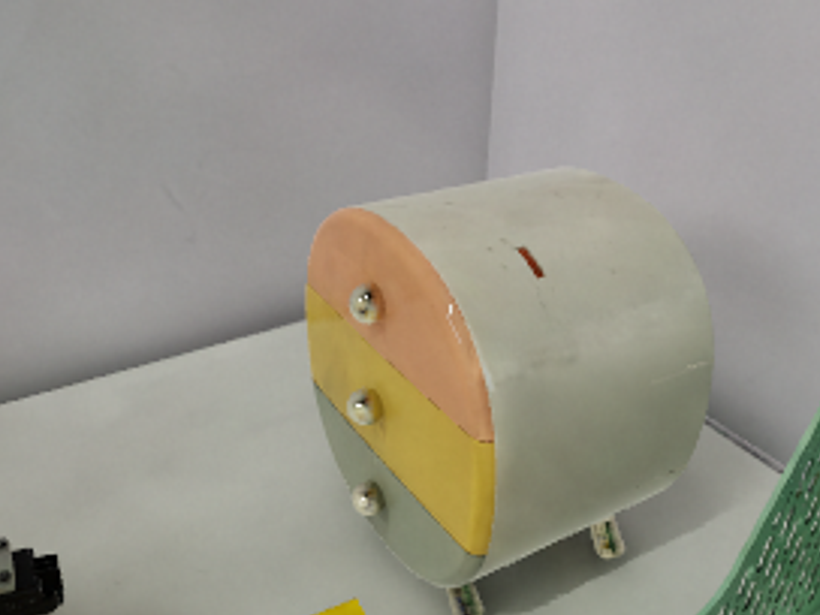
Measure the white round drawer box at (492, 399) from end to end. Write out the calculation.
Physical size ≈ 26.9 cm
Endpoints: (324, 431), (713, 358)
Size in the image = √((713 - 324)² + (431 - 358)²) = 396 px
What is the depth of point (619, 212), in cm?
50.9
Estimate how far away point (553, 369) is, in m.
0.454
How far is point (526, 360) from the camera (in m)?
0.446
